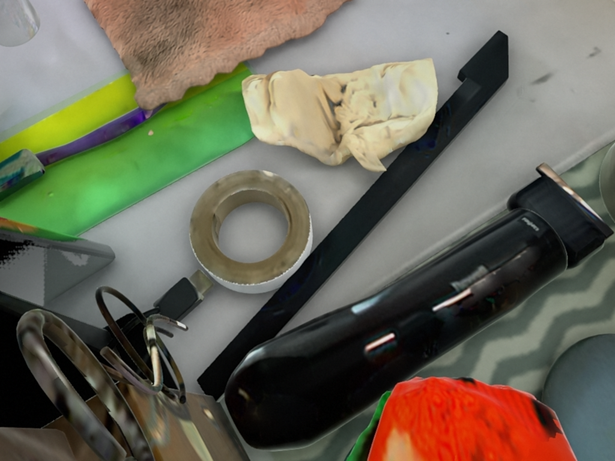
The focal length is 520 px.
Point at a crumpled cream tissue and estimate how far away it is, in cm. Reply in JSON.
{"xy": [280, 105], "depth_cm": 24.5}
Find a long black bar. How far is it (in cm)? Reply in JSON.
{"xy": [303, 286], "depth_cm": 23.6}
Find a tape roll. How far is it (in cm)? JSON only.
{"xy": [231, 194], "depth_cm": 24.3}
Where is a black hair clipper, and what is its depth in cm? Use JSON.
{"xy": [350, 361], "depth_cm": 19.9}
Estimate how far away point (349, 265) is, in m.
0.246
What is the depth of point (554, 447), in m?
0.153
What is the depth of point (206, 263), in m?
0.232
